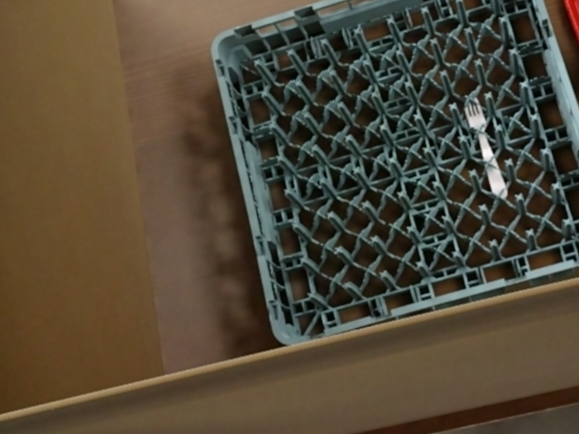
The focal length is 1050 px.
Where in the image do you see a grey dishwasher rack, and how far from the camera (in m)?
[252,170], 1.565 m

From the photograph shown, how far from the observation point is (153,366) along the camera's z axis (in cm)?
155.5

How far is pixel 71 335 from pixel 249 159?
0.404 metres

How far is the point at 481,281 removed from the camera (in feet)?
4.914

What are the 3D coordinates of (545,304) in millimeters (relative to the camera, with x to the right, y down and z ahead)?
(176, 60, 708)

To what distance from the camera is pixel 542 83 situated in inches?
60.42

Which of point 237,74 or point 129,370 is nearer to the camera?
point 129,370

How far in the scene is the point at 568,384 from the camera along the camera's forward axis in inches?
54.28

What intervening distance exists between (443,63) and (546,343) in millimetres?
755

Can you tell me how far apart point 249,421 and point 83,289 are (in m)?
0.408

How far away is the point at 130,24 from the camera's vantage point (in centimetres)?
174.7

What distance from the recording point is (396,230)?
1530 mm

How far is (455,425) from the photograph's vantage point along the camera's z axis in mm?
1464

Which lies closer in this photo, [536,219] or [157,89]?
[536,219]

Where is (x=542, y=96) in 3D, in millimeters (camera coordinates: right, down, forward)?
(374, -178, 1521)

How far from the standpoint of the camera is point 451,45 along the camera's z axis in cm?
158.5

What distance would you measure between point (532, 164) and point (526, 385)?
0.386m

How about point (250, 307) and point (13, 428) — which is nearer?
point (13, 428)
